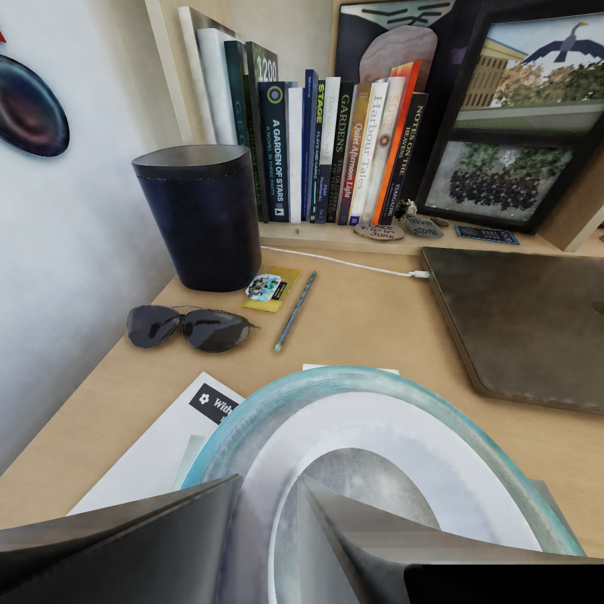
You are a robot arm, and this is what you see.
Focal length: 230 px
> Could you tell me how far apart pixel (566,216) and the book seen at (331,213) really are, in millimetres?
369 millimeters
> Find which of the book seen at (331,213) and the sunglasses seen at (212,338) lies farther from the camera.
the book
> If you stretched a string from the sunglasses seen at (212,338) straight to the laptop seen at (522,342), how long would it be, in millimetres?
322 millimeters
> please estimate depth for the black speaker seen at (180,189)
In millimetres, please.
222 millimeters
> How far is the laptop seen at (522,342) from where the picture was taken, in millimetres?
249 millimeters
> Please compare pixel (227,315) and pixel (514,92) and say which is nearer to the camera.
pixel (227,315)
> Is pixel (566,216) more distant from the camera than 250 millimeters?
yes
